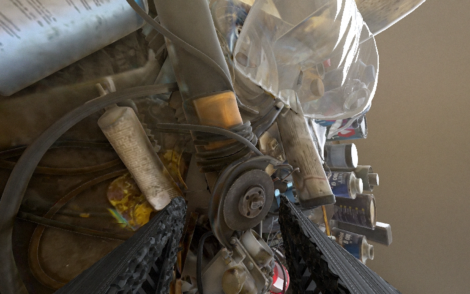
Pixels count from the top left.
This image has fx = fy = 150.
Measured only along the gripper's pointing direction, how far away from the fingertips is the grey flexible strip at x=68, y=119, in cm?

6.1 cm.

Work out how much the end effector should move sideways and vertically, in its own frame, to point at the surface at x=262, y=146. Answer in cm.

5.8 cm to the right; 7.4 cm down.

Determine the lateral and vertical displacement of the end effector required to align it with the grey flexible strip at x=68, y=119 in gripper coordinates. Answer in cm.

14.5 cm to the left; 3.4 cm up.

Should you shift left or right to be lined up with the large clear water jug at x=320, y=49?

Right.

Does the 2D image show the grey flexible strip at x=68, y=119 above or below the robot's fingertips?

Above.

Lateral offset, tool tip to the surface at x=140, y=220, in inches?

4.7 in to the left.

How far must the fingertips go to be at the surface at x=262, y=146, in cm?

21.5 cm.

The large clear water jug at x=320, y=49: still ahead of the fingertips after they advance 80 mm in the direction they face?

Yes.

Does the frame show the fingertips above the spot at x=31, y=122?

No.

